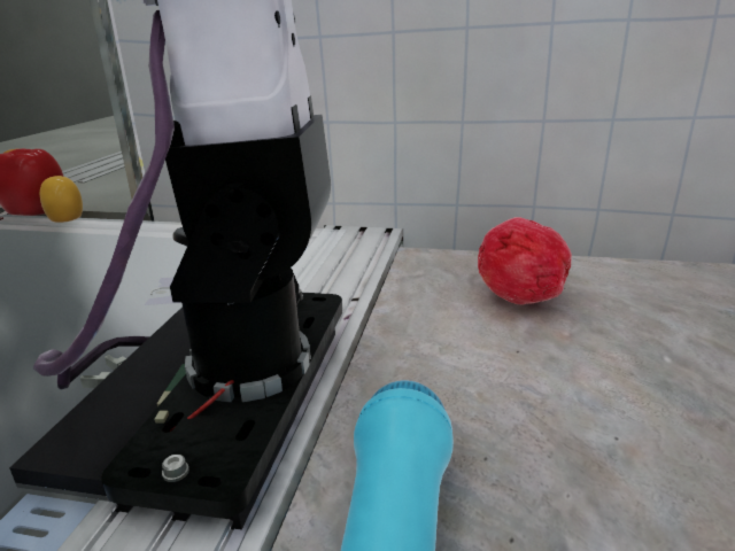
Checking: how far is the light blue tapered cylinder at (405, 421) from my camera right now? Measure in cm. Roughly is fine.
24 cm
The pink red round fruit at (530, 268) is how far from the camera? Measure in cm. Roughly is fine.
39 cm
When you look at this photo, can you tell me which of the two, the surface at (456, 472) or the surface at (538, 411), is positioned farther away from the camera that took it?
the surface at (538, 411)
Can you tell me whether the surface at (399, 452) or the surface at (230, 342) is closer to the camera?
the surface at (399, 452)
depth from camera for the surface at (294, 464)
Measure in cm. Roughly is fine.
28 cm
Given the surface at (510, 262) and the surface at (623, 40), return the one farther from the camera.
the surface at (623, 40)
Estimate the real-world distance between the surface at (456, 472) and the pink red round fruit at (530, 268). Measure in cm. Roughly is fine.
18 cm
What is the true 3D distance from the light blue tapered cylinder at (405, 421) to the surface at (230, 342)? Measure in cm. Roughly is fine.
10 cm
